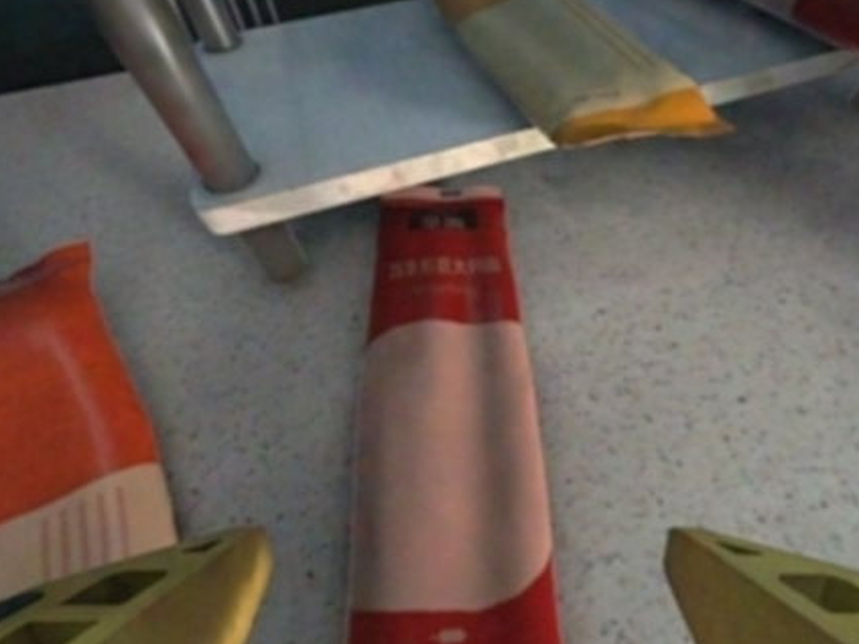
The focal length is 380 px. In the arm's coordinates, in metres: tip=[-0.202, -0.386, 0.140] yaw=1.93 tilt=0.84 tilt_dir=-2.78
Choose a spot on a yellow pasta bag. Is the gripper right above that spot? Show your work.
Yellow pasta bag: at (549, 57)
Where the gripper would land: (464, 556)
Offset right in the picture ≈ 0.048 m
Offset up in the picture ≈ 0.211 m
Picture right, in the arm's axes = (cos(yaw), sin(yaw)) = (cos(1.93), sin(1.93)) = (-0.352, 0.936)
Picture up, in the arm's axes = (-sin(yaw), cos(yaw)) = (-0.936, -0.352)
Move = offset right · picture right + offset up · picture up = 0.048 · (-0.352, 0.936) + 0.211 · (-0.936, -0.352) = (-0.214, -0.029) m
Target = tip + move = (-0.202, -0.386) + (-0.214, -0.029) = (-0.416, -0.415) m
Distance to move = √((-0.214)² + (-0.029)²) = 0.216 m
Lined up (within 0.02 m)? 0.216 ≥ 0.02, so no
